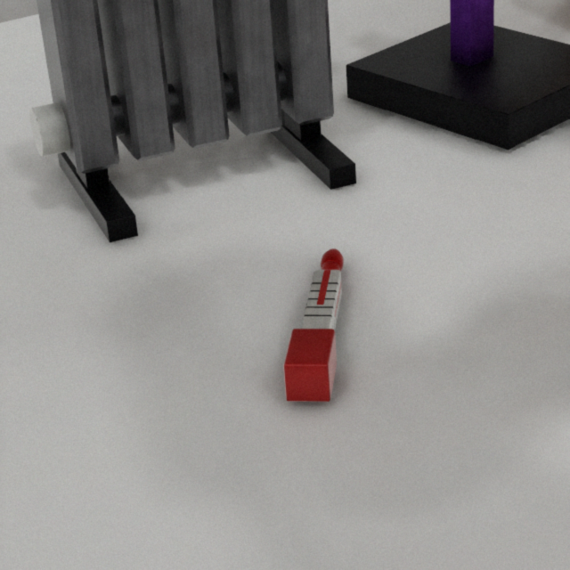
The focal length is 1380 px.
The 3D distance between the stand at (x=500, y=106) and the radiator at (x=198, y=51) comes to 0.11 m.
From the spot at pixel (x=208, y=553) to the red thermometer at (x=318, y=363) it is 0.07 m.
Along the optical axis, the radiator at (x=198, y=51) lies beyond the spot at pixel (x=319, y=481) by 0.12 m.
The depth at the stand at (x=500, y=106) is 0.50 m.
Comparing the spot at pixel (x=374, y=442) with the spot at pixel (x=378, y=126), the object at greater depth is the spot at pixel (x=378, y=126).
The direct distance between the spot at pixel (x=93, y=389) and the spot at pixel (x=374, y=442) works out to 0.08 m.
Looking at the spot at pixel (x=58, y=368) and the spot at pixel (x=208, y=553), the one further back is the spot at pixel (x=58, y=368).
